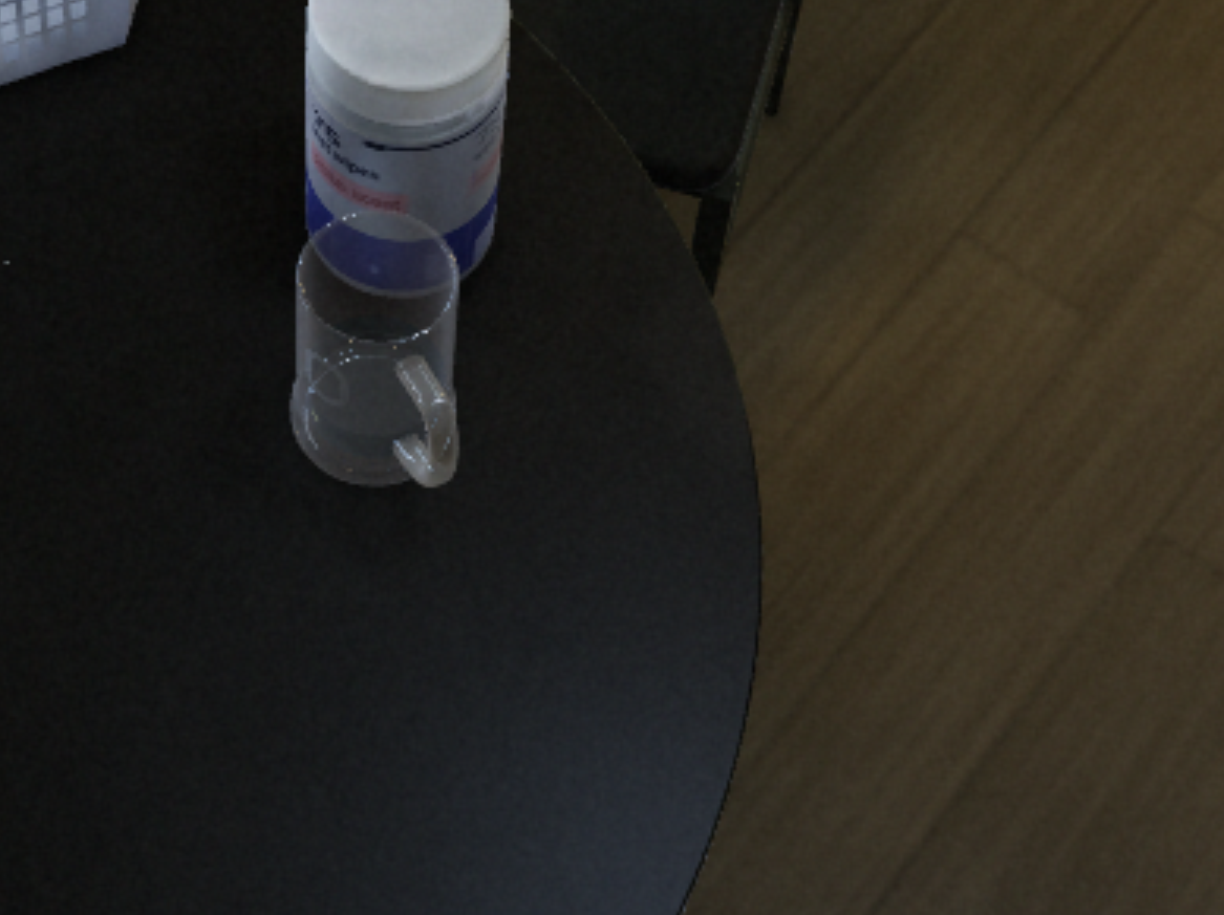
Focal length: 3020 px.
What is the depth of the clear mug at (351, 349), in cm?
161.6
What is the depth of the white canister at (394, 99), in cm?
160.9
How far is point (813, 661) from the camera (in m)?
2.531
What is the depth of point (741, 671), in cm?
167.9
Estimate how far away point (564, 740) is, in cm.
164.5
